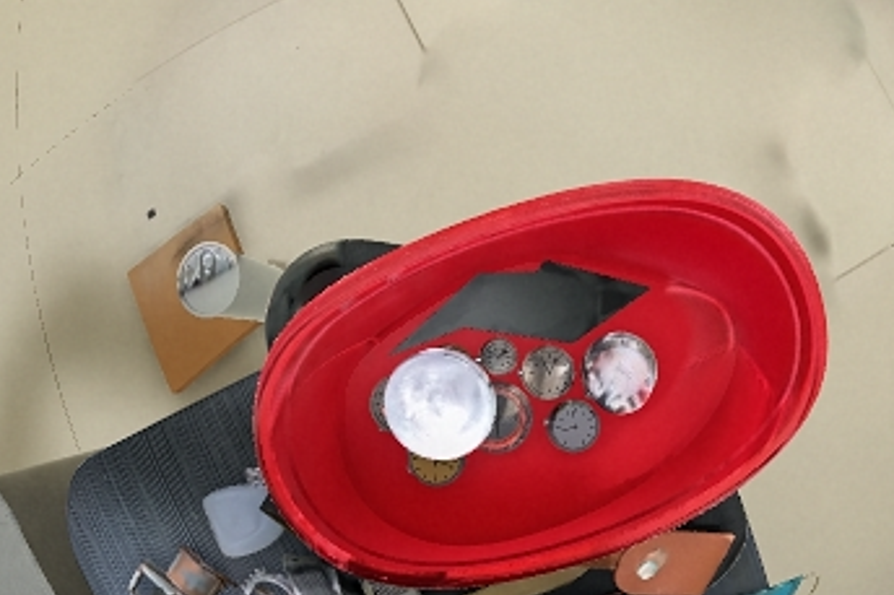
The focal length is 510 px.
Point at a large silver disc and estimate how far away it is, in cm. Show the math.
Location: (458, 409)
Opposite edges: (440, 348), (440, 459)
Size in the image = 459 − 348 = 111 px
True size ≈ 4.5 cm
Depth = focal length × true size ÷ size in the image = 510 × 4.5 ÷ 111 = 20.7 cm
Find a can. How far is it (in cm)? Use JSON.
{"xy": [217, 279], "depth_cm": 37.8}
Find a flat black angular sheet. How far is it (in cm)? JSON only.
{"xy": [567, 294], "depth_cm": 22.5}
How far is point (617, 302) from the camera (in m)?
0.225
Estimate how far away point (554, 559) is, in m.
0.166
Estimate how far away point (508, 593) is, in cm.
22.5
